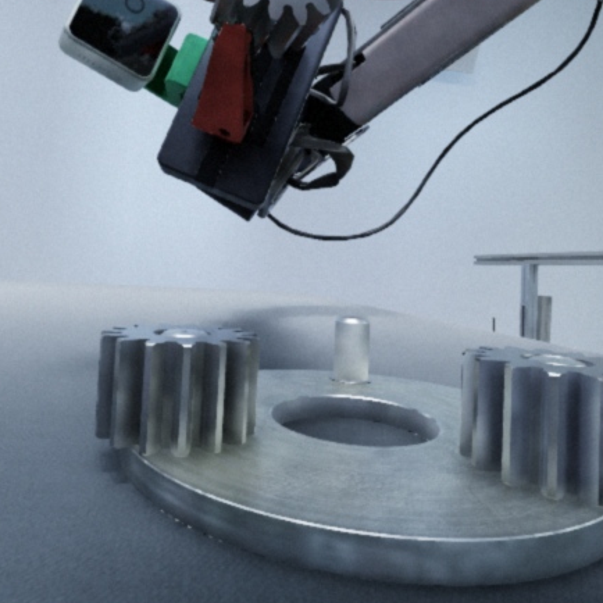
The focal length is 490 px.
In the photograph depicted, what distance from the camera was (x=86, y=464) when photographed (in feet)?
0.415

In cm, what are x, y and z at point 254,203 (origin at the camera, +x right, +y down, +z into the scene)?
(-2.2, -4.4, 21.3)

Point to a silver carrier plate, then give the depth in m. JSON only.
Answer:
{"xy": [411, 516], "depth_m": 0.097}

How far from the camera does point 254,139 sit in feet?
0.691

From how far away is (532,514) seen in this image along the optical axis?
4.03 inches

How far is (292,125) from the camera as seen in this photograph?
0.215 meters

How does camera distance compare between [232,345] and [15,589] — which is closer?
[15,589]

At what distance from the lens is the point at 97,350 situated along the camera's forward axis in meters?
0.280

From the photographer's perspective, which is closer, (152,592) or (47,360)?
(152,592)

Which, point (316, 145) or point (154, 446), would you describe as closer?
point (154, 446)

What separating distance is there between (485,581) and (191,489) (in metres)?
0.054

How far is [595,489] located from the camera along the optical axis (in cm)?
10.8

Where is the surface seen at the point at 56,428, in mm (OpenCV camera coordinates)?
(-76, 38, 150)

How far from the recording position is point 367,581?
0.091 m

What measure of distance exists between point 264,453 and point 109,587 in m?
0.046

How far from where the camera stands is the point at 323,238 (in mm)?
578

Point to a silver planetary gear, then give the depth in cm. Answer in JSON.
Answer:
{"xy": [189, 385], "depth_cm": 11.4}

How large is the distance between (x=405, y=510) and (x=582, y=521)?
33 millimetres

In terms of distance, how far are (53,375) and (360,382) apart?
0.133 meters
